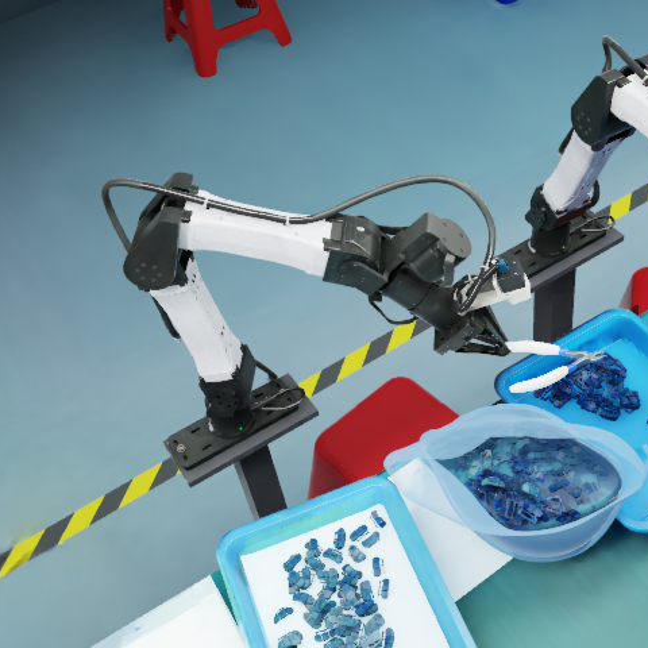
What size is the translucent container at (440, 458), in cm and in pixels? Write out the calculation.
Real size ≈ 25.1 cm
Opposite edges: (442, 427), (611, 523)
Size in the image = √((611 - 442)² + (523 - 427)²) = 194 px
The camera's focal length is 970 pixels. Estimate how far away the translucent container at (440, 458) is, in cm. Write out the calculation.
Depth = focal length · real size / size in the image = 970 · 25.1 / 194 = 125.5 cm
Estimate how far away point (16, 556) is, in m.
2.232
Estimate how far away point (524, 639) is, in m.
1.217
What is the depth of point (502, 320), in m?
2.553
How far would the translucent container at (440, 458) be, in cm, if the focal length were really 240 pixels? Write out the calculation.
Depth = focal length · real size / size in the image = 240 · 25.1 / 194 = 31.1 cm
